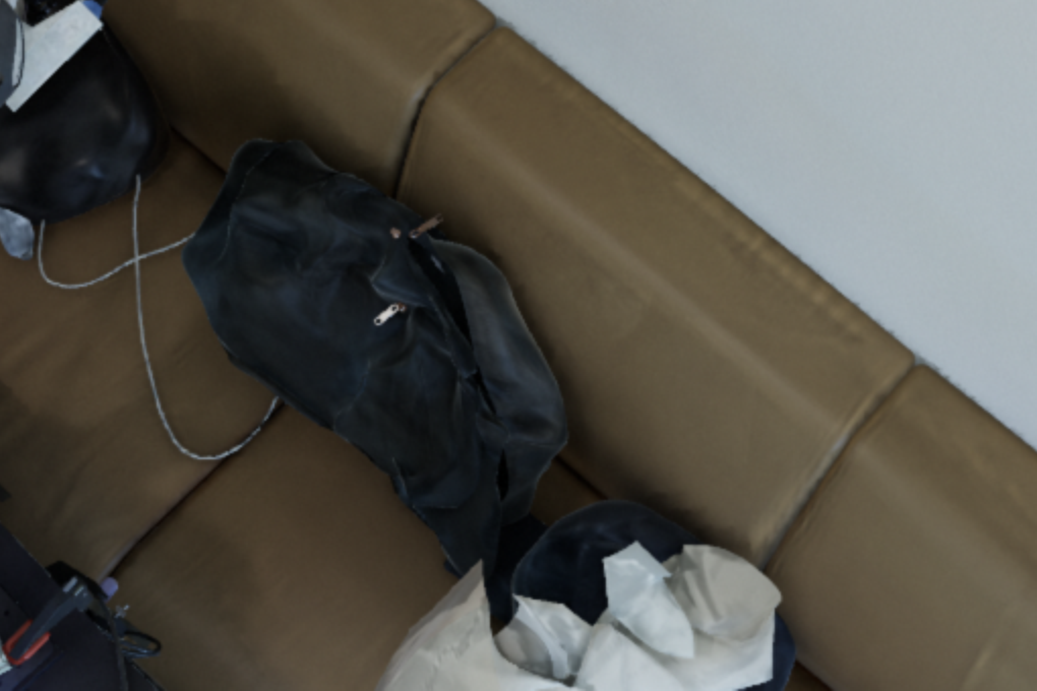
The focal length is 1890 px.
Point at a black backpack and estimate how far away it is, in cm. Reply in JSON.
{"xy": [281, 261], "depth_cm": 213.7}
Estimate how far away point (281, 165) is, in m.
2.128
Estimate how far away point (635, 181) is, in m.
2.006
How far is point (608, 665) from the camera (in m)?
1.977
